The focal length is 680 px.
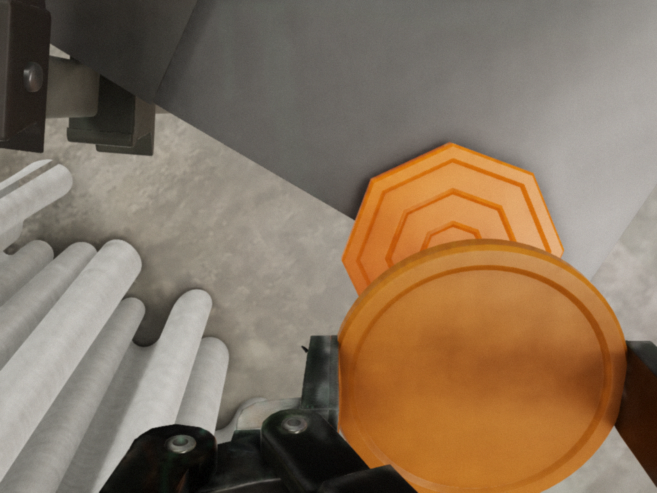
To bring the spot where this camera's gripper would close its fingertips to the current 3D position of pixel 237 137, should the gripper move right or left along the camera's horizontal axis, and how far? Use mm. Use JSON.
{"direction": "left", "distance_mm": 62}

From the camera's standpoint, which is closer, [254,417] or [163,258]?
[254,417]

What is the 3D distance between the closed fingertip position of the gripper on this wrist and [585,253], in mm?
71

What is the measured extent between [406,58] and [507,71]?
0.031m

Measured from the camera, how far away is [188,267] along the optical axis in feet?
3.529

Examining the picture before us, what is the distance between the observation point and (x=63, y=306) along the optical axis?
0.774 metres

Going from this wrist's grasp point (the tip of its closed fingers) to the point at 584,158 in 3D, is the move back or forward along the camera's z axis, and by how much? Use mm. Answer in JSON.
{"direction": "forward", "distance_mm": 40}

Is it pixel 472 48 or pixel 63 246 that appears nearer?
pixel 472 48

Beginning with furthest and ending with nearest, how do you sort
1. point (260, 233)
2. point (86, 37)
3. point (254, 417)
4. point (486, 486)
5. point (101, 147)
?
point (260, 233)
point (101, 147)
point (86, 37)
point (486, 486)
point (254, 417)

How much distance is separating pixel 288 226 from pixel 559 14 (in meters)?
0.876

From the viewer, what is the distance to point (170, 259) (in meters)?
1.073

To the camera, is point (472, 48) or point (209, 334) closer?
point (472, 48)

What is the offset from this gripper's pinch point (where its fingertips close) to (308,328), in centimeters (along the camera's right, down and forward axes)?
(-6.7, 10.4, 93.0)

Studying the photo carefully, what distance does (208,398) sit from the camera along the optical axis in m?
0.922

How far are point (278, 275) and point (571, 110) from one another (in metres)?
0.893

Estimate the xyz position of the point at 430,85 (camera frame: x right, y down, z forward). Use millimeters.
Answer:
(30, -48, 203)

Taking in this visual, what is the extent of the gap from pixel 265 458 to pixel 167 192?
0.976 meters

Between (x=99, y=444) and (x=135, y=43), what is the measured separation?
29.30 inches

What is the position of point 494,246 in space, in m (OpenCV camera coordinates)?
(0.036, 0.000, 0.146)

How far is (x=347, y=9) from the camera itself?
7.80 inches

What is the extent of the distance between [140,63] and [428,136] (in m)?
0.087

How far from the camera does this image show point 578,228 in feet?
0.698

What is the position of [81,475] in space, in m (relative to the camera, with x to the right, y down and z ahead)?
(-0.283, 0.262, 0.778)

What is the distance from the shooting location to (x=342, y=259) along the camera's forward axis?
0.209 m

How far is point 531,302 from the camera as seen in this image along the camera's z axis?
0.492 feet

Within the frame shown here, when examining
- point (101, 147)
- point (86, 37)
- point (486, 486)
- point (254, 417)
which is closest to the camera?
point (254, 417)

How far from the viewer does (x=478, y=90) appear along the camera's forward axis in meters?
0.203
